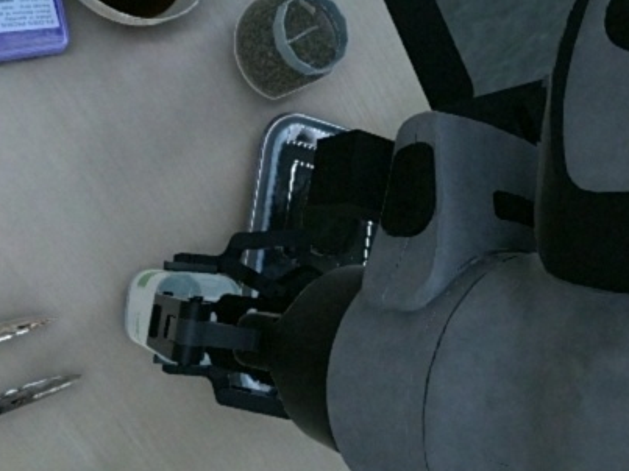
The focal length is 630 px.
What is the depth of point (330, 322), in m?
0.220
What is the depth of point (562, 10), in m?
1.908
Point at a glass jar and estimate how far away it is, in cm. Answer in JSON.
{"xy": [266, 52], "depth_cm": 48.9}
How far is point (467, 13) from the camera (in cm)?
169.2
